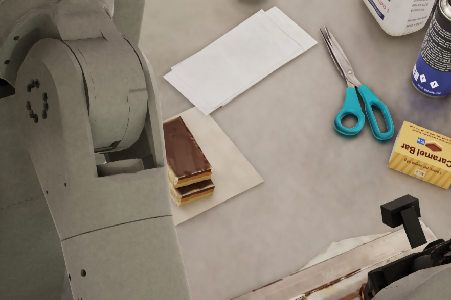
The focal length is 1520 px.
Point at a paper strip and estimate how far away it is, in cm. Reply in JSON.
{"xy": [215, 88], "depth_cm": 221.8}
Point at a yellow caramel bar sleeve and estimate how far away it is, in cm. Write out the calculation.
Location: (439, 168)
Endpoints: (417, 178), (434, 132)
Size in the image = √((434 - 417)² + (178 - 132)²) = 49 px
True size ≈ 7.5 cm
Distance from the camera = focal length × true size / size in the image = 1520 × 7.5 / 49 = 232.7 cm
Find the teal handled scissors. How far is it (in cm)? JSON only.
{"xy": [353, 103], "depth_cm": 223.5}
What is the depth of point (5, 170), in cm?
178.4
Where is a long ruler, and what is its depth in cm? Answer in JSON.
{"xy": [380, 253], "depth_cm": 209.0}
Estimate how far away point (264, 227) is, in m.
2.087
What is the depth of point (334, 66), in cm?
228.8
